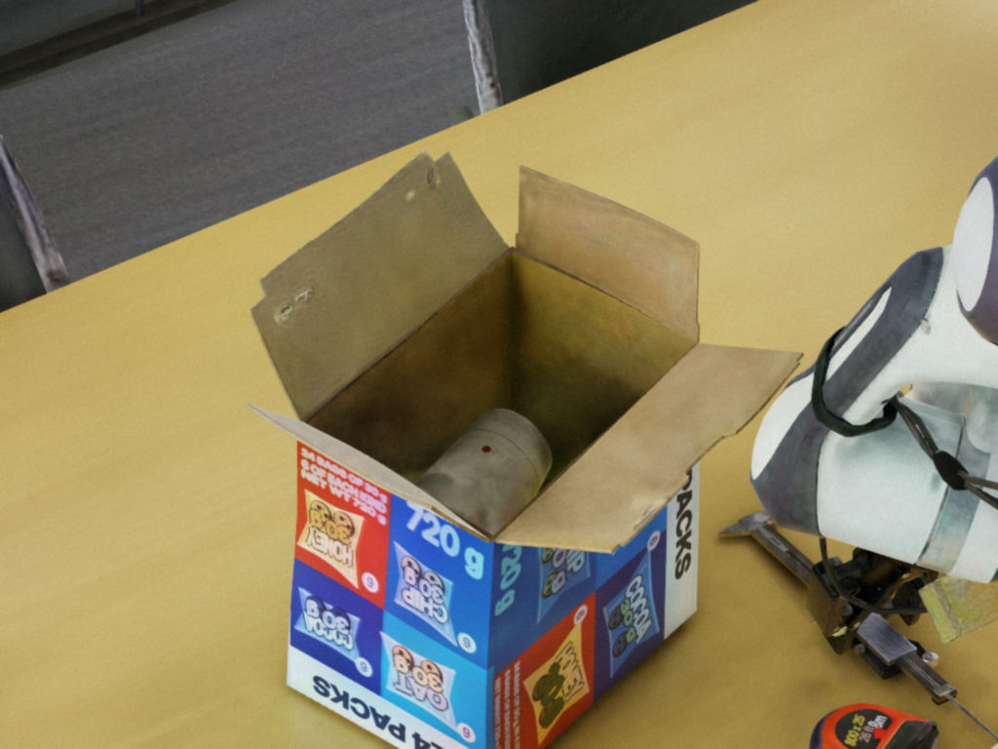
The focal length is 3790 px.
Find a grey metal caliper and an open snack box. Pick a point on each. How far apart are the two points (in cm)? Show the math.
Grey metal caliper: at (881, 637), depth ~ 257.3 cm
Open snack box: at (460, 611), depth ~ 237.2 cm
Difference in the image plane ~ 28.5 cm
Depth difference = 257.3 - 237.2 = 20.1 cm
Distance = sqrt(difference in the image plane**2 + depth difference**2) = sqrt(28.5**2 + 20.1**2) = 34.9 cm
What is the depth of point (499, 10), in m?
3.15
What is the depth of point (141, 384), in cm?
279.4
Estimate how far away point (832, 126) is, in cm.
308.4
